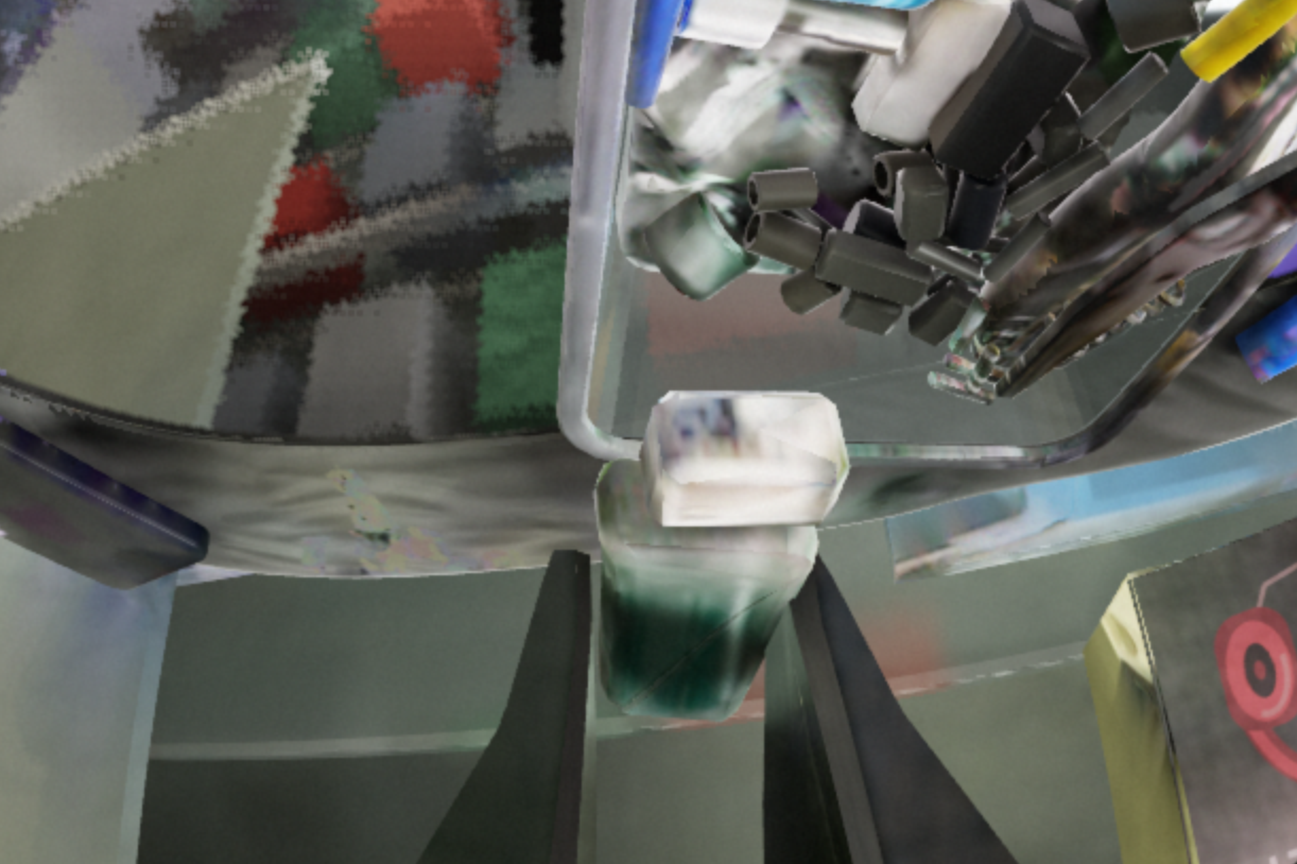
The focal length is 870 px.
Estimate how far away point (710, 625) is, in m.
0.105
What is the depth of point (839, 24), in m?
0.111
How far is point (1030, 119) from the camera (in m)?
0.110
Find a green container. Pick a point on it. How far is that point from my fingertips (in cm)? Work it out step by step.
Where the fingertips would meet: pixel (683, 614), depth ≈ 11.4 cm
Green container: pixel (678, 548), depth ≈ 8.5 cm
Forward = object depth - fingertip depth = 8.5 - 11.4 = -2.9 cm
Right of the fingertips ≈ -0.3 cm
Down from the fingertips ≈ -1.2 cm
Straight-line distance = sqrt(forward^2 + right^2 + down^2) = sqrt((-2.9)^2 + (-0.3)^2 + (-1.2)^2) = 3.2 cm
